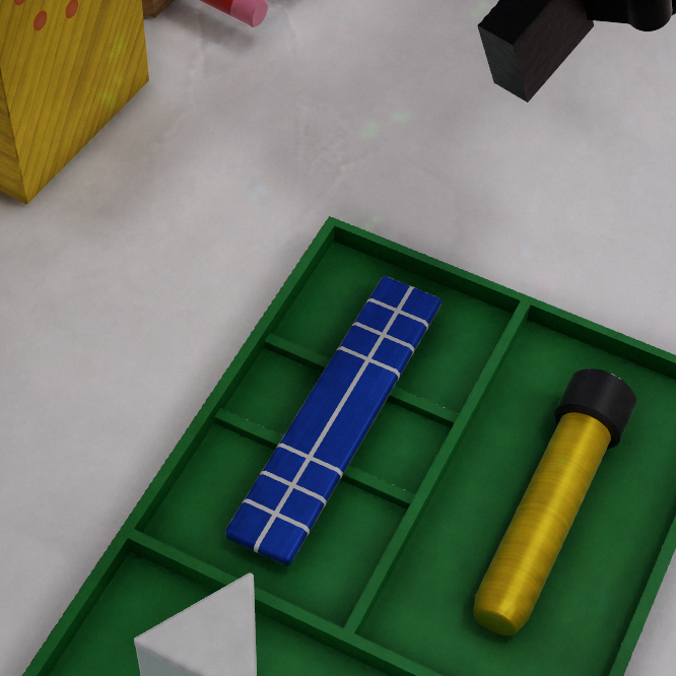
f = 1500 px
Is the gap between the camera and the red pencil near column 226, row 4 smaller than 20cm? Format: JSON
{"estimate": false}
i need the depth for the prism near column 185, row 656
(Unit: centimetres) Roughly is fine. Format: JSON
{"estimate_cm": 27}
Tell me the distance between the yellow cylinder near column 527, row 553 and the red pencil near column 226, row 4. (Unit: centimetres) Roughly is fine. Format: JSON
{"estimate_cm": 18}
